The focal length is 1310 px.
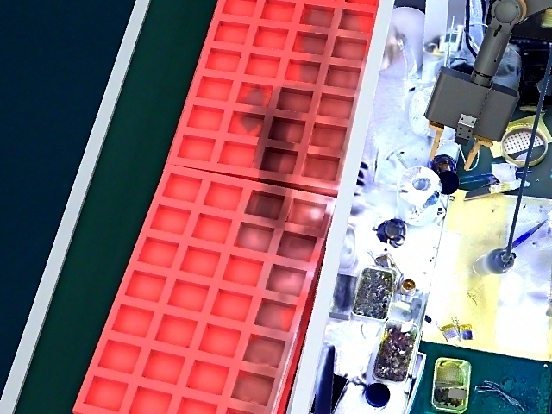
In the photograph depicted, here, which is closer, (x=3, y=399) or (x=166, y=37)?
(x=3, y=399)

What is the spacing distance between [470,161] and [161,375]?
657 mm

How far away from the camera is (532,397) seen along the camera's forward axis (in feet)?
7.292

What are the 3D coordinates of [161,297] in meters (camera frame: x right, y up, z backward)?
(-0.200, -0.159, -2.286)

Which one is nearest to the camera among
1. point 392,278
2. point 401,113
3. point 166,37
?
point 392,278

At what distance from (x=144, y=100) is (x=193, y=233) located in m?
0.374

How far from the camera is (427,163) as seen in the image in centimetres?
239.2

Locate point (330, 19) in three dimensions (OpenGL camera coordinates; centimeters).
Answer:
(10.9, 37.4, -261.0)

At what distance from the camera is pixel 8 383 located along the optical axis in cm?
229.0

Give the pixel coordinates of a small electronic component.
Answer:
(462, 330)

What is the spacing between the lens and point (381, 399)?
2.147m

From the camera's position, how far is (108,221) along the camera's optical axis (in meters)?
2.460

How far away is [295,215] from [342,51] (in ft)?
1.262

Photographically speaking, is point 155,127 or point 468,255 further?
point 155,127

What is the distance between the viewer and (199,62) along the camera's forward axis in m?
2.553

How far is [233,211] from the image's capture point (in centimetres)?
236.9

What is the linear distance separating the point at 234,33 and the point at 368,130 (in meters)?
0.368

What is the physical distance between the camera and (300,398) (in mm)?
1262
